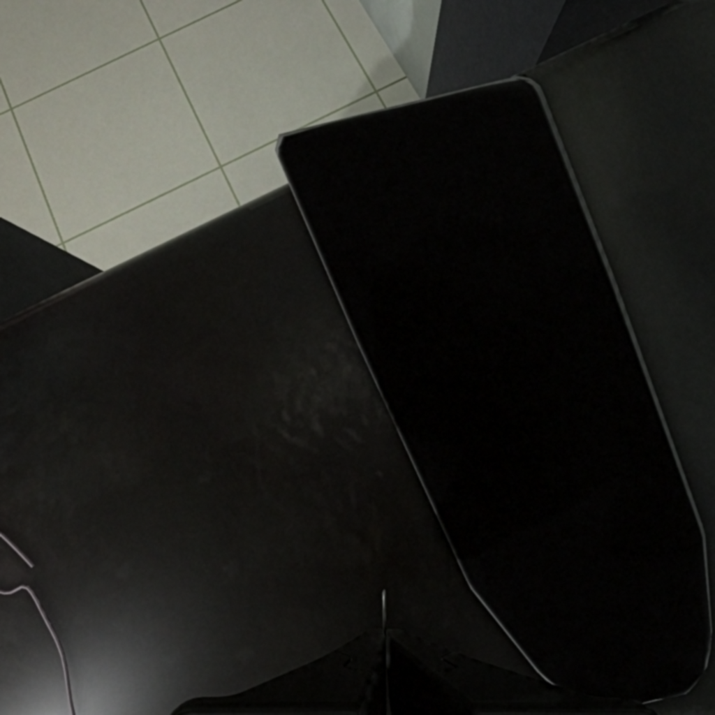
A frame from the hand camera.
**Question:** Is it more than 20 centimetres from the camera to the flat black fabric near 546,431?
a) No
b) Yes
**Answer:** a

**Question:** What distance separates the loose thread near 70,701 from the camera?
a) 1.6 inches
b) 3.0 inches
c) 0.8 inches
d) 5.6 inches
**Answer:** d

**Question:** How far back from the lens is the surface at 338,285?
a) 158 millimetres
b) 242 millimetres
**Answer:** a

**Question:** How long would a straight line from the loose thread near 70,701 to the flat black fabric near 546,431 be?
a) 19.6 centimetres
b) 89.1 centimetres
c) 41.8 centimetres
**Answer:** a

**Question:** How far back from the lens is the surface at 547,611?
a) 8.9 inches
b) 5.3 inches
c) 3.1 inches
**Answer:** b

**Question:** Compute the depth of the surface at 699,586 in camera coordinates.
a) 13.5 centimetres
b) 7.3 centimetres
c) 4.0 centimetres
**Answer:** a

